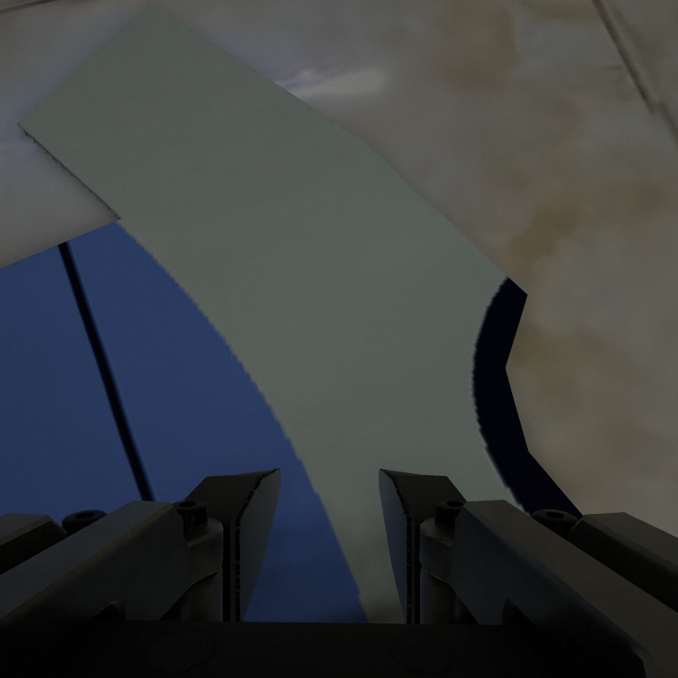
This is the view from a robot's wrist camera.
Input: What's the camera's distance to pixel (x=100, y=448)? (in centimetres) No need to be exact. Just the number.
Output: 19
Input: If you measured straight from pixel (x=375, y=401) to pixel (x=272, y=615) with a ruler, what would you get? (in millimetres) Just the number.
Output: 85
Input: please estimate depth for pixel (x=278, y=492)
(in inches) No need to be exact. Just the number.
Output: 5
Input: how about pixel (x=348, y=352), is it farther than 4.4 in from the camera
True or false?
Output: true
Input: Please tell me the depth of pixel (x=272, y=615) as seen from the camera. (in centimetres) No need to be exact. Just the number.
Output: 18
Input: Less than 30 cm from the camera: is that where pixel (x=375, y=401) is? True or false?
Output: true
